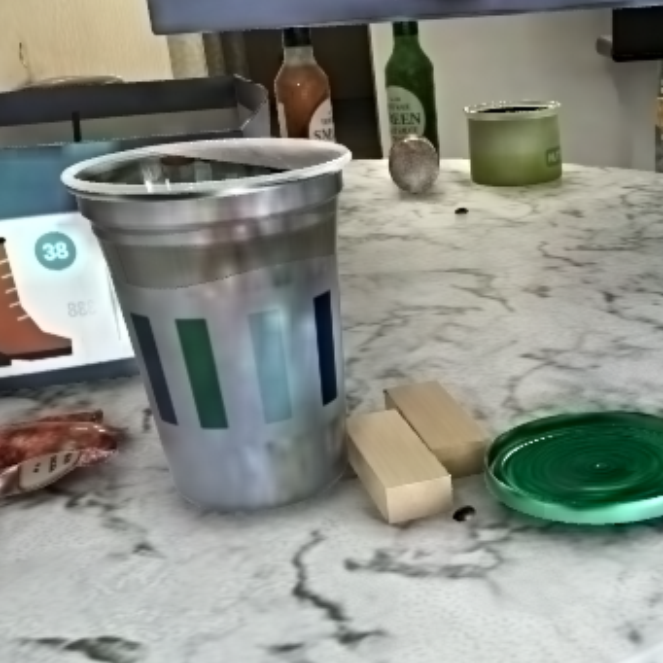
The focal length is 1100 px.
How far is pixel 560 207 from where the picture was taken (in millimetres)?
901

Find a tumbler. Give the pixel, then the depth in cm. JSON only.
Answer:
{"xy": [224, 360], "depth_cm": 39.6}

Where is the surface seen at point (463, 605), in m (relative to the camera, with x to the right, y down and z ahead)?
(0.041, 0.086, 0.339)

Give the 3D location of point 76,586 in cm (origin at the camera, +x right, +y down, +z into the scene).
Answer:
(-8.7, 8.7, 38.4)

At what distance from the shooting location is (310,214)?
0.392 metres

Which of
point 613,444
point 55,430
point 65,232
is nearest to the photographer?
point 613,444

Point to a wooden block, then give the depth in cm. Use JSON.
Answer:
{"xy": [397, 485], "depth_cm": 39.5}

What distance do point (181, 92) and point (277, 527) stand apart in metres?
0.512

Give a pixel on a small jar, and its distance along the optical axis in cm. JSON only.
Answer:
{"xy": [415, 172], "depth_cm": 100.1}

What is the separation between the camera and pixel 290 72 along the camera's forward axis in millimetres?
1040

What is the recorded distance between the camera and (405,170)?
1.000 metres

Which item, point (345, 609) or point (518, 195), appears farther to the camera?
point (518, 195)

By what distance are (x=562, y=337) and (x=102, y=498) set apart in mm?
260

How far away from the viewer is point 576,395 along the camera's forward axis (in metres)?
0.501

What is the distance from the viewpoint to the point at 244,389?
0.400 metres

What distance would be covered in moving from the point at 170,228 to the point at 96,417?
0.177 meters

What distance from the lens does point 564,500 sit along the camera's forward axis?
1.246ft

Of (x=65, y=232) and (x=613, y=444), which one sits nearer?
(x=613, y=444)

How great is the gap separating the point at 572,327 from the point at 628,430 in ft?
0.559

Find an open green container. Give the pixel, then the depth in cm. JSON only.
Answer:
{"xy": [529, 127], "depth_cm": 98.3}

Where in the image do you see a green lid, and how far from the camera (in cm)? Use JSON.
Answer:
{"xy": [638, 483], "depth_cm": 38.5}

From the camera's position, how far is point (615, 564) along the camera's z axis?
0.350 meters
